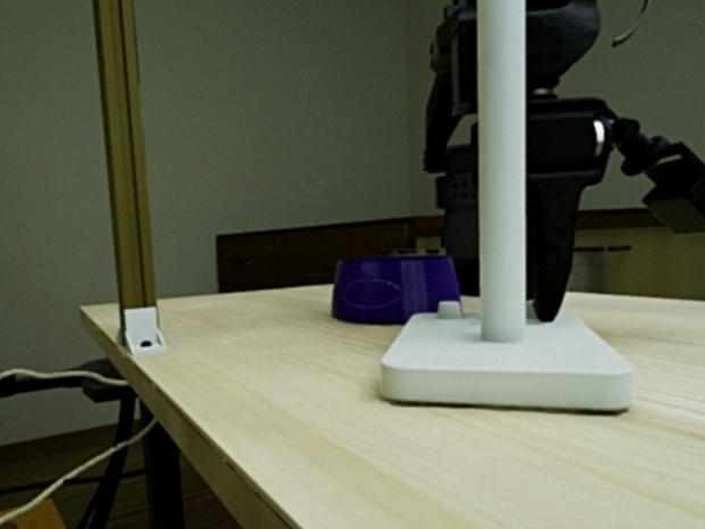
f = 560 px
Question: depth of the purple bowl located at (x=402, y=283)
Report lengths in millimetres. Number only.
Answer: 375

Question: How far away from the viewer does pixel (x=376, y=321) sit? Report lengths in millimetres. Number only.
Answer: 374

Question: How far does the camera sit from pixel (x=165, y=406)? Report lengths in millimetres. Number only.
Answer: 221

Question: Please identify which of pixel (x=546, y=331) and pixel (x=153, y=494) is nearest the camera.
Answer: pixel (x=546, y=331)

Question: I'd like the distance from the camera to pixel (x=199, y=431). Report lengths in millimetres. Number only.
Answer: 176

Question: Distance of pixel (x=158, y=330) from the lens? Report lengths in millimetres. Number only.
Answer: 317

Question: How far back from the lens is pixel (x=127, y=325)? Report lengths in millimetres. Number only.
Answer: 308

